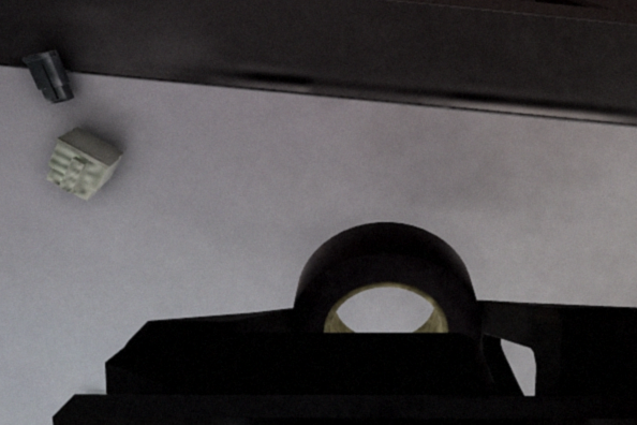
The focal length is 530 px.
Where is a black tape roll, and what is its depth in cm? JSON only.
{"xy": [371, 253], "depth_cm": 15.8}
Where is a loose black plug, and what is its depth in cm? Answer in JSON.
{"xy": [56, 82], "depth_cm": 19.3}
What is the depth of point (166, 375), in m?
0.10
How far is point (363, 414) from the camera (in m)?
0.08
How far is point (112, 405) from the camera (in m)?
0.08
